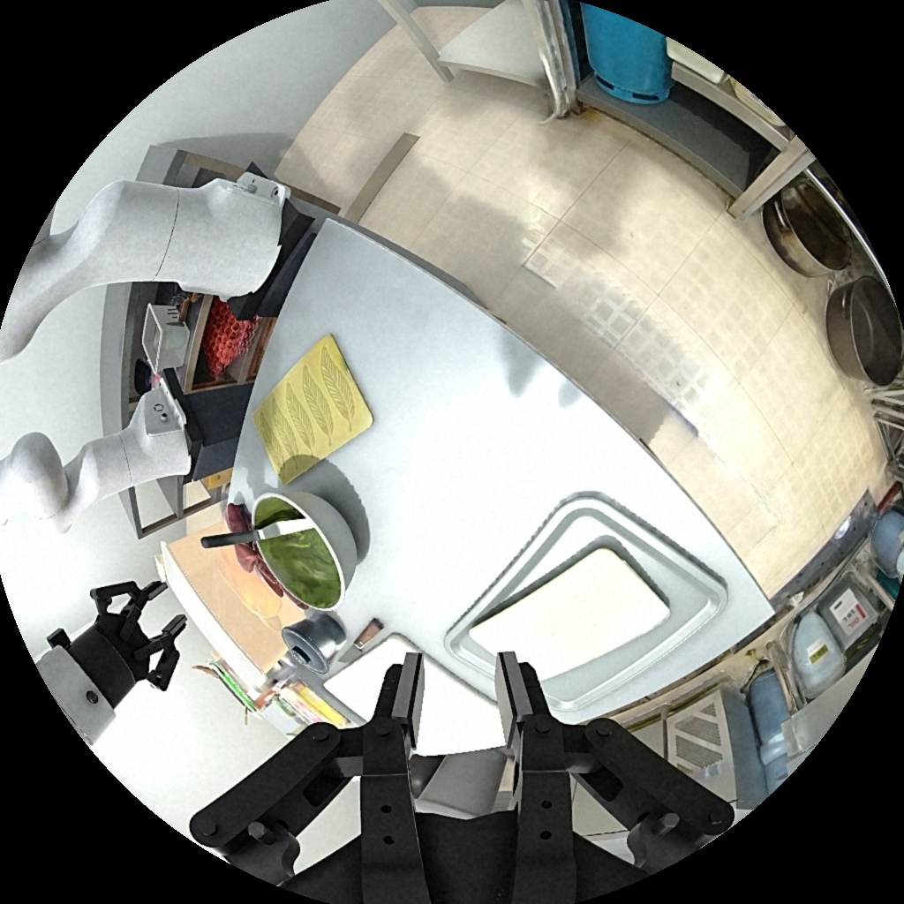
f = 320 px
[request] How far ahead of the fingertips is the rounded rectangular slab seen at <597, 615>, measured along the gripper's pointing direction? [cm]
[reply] 15.9cm
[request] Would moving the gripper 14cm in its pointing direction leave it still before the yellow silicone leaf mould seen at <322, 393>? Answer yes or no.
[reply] yes
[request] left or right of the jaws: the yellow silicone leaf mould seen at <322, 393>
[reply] left
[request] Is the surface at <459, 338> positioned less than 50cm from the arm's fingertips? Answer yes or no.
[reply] yes
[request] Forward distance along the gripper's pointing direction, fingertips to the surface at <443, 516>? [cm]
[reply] 22.1cm
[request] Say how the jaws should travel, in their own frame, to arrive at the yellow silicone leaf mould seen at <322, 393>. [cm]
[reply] left: 15.0cm / up: 13.4cm / forward: 24.8cm
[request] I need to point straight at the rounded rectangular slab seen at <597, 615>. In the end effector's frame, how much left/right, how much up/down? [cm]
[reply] right: 14.4cm / down: 9.1cm
